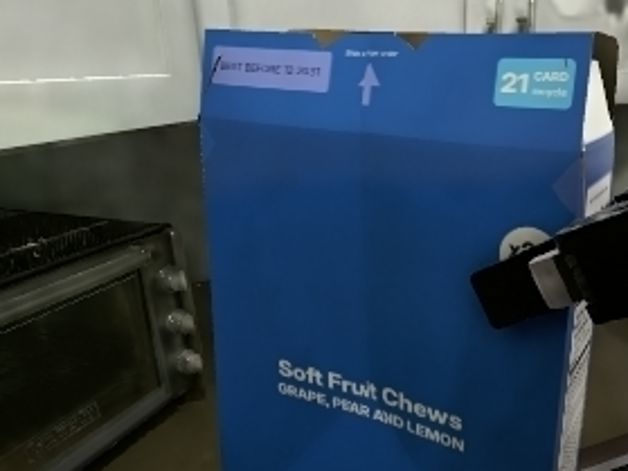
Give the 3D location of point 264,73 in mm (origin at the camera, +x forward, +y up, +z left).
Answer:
(258, 63, 17)

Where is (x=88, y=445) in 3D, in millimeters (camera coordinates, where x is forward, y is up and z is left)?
(859, -268, 274)

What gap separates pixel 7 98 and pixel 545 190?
0.584 meters

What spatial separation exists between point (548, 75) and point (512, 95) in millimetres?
13

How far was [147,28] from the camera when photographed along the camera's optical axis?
808 millimetres

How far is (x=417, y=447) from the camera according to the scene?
0.828ft

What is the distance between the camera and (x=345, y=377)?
0.882 ft

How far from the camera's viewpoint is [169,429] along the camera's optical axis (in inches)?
38.47

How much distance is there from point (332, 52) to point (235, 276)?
10.9cm

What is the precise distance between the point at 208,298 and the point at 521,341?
1102mm

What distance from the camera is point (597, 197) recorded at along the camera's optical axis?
20.1 centimetres

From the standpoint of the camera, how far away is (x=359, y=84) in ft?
0.759

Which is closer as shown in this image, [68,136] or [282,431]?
[282,431]

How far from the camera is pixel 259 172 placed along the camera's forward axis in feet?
0.873

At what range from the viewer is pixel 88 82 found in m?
0.727
